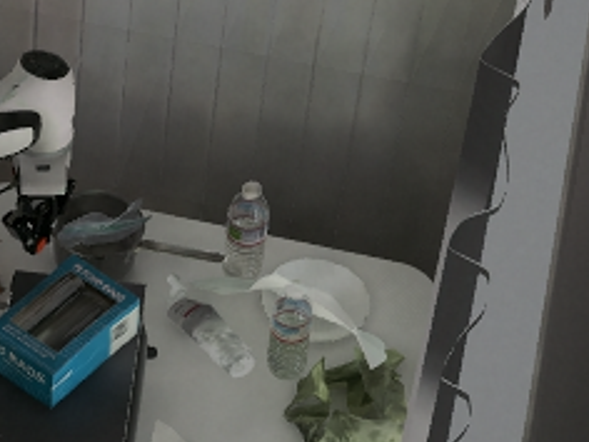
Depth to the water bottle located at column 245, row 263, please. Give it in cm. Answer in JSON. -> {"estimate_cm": 444}
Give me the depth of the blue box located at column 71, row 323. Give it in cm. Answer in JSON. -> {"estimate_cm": 405}
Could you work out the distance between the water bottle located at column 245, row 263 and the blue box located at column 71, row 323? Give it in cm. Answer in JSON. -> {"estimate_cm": 47}
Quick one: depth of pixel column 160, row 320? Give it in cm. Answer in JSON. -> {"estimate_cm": 441}
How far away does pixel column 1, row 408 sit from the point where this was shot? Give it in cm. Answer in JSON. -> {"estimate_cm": 399}
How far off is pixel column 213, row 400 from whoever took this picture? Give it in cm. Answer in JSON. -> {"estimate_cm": 431}
